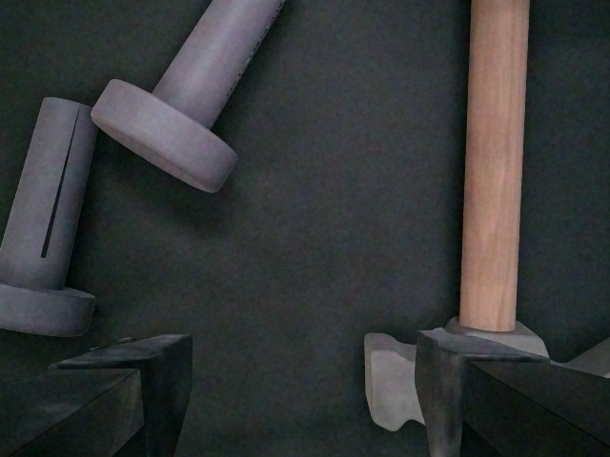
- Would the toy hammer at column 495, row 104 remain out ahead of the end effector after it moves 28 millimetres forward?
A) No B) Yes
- B) Yes
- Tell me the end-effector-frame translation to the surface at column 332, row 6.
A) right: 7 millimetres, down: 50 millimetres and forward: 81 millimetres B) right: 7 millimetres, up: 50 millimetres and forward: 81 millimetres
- B) right: 7 millimetres, up: 50 millimetres and forward: 81 millimetres
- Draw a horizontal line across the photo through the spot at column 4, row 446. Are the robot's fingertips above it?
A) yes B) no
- A) yes
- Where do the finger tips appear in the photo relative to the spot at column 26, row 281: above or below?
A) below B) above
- A) below
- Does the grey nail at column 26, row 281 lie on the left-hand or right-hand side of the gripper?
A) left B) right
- A) left
